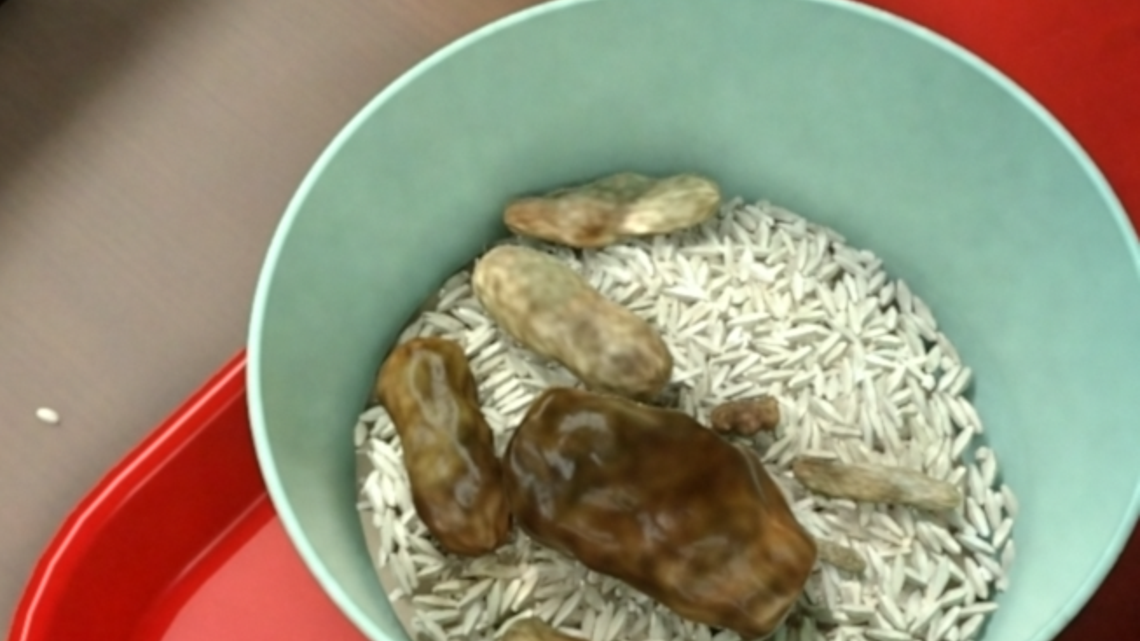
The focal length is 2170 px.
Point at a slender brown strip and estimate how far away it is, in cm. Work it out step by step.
Position in the image: (912, 489)
Edge pixels: (792, 474), (959, 493)
Size in the image = √((959 - 792)² + (493 - 474)²) = 168 px
True size ≈ 2.4 cm
Distance from the camera = focal length × true size / size in the image = 2170 × 2.4 / 168 = 31.0 cm
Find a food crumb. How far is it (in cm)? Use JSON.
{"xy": [737, 418], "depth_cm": 30.6}
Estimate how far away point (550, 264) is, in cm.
31.0
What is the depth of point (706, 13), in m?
0.31
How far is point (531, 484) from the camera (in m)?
0.29
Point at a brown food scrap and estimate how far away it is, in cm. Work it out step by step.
Position in the image: (425, 379)
Edge pixels: (403, 461), (494, 431)
Size in the image = √((494 - 403)² + (461 - 431)²) = 96 px
True size ≈ 1.3 cm
Distance from the camera = focal length × true size / size in the image = 2170 × 1.3 / 96 = 29.4 cm
